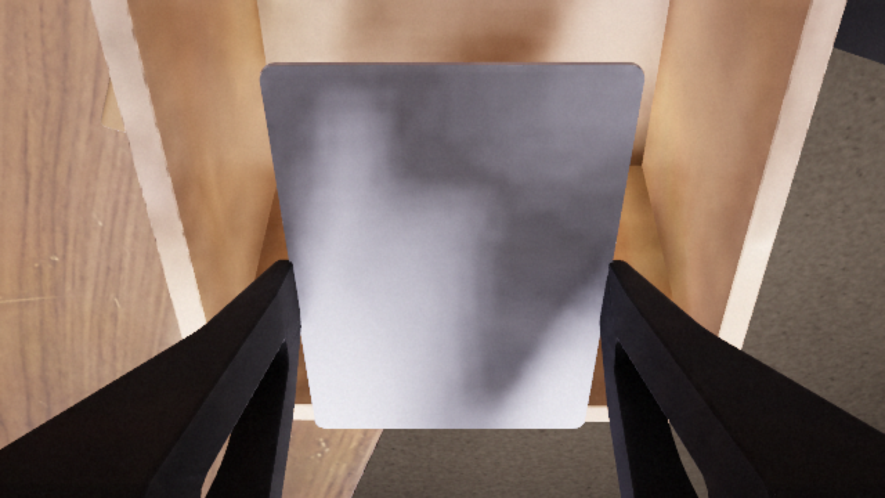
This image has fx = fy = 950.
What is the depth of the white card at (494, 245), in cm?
15.6
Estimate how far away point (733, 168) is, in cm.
18.1
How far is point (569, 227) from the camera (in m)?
0.154
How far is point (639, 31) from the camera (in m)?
0.241
